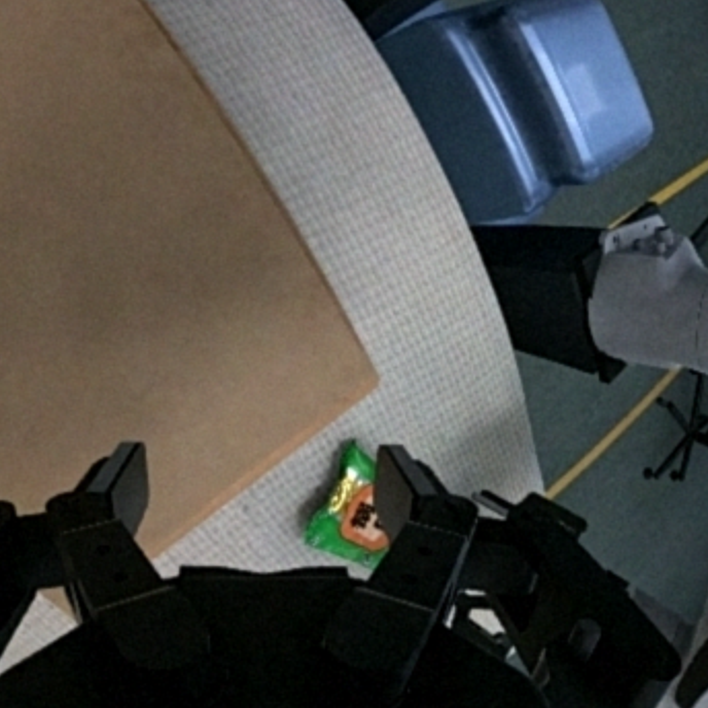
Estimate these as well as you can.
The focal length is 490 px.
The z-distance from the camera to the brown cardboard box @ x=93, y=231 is 21.6 centimetres.
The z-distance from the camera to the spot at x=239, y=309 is 25.9 centimetres.
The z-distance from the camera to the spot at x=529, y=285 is 61.3 centimetres.
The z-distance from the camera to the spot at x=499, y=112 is 50.9 centimetres.
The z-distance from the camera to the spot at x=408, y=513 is 11.6 centimetres.
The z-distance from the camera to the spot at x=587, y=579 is 8.2 centimetres.
